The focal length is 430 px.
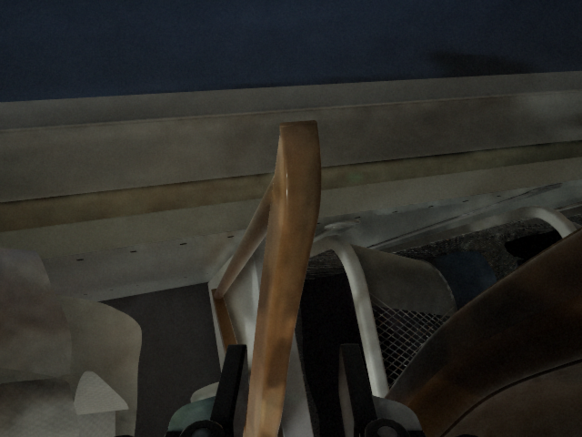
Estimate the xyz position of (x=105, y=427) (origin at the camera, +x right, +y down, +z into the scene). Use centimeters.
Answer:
(-13.2, 14.8, 30.1)

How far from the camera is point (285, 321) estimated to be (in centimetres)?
18.2

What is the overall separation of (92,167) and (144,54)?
77 millimetres

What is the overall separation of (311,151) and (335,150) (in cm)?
9.9

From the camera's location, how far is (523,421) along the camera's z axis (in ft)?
0.574

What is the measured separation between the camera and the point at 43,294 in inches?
4.92

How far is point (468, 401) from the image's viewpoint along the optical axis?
14.8 cm

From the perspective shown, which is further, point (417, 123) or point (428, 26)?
point (417, 123)

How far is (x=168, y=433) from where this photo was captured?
0.118 m

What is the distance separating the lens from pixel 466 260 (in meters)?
0.554

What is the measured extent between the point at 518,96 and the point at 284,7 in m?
0.133

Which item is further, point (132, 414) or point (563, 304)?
point (132, 414)

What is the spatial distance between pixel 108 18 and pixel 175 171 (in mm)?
108

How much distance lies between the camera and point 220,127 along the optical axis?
0.172m

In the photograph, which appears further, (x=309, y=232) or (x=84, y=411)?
(x=84, y=411)

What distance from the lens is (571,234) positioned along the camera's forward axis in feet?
0.347

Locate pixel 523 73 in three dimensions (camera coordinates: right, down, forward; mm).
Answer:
(110, -69, 201)
